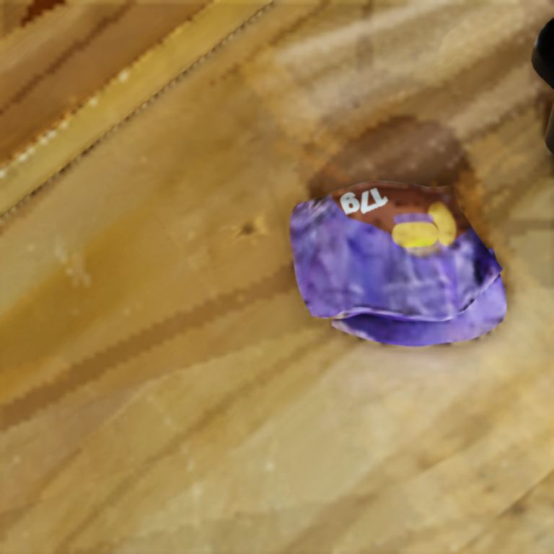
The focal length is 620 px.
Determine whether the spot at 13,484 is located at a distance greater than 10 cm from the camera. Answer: yes
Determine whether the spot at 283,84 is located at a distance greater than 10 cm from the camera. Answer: yes
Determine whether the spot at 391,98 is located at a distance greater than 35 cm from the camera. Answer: no
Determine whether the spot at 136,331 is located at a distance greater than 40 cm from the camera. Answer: no
